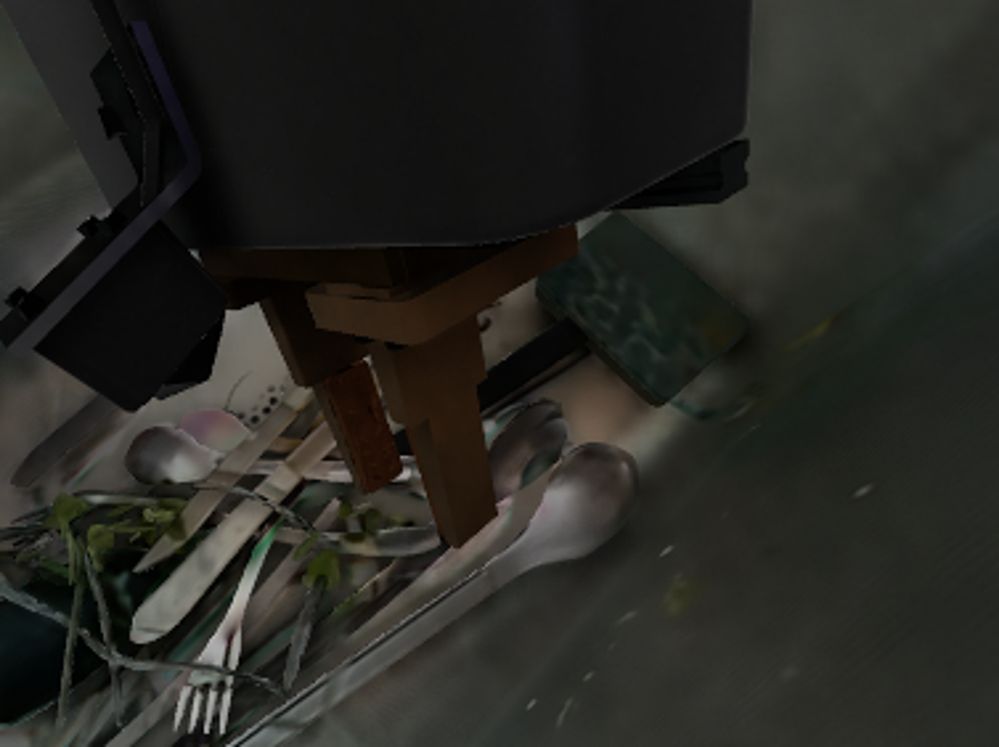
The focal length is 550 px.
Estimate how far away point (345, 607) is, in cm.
26.5
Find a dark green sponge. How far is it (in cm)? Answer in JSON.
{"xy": [610, 298], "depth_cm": 31.4}
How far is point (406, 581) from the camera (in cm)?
27.7
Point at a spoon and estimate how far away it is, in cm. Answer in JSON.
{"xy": [192, 462], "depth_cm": 29.5}
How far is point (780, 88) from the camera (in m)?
0.242
